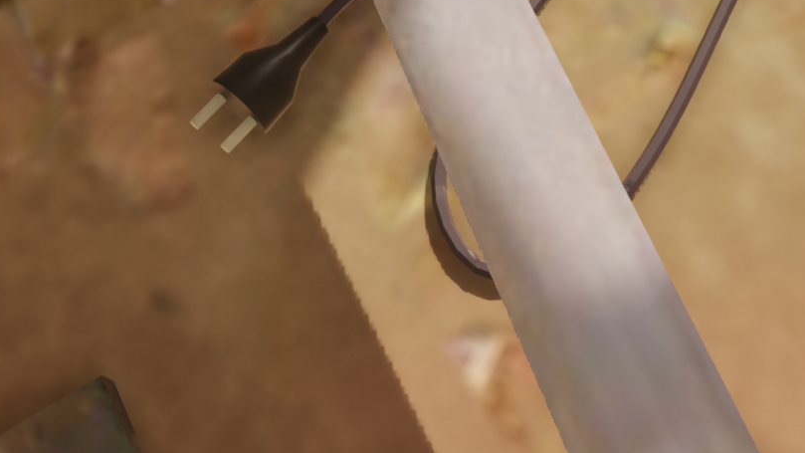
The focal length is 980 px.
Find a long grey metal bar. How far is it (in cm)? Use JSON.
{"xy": [603, 332], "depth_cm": 28.7}
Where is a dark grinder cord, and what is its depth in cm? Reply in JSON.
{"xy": [264, 81], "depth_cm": 40.0}
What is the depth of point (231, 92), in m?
0.396
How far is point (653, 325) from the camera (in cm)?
28.5
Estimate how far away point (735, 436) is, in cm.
27.0
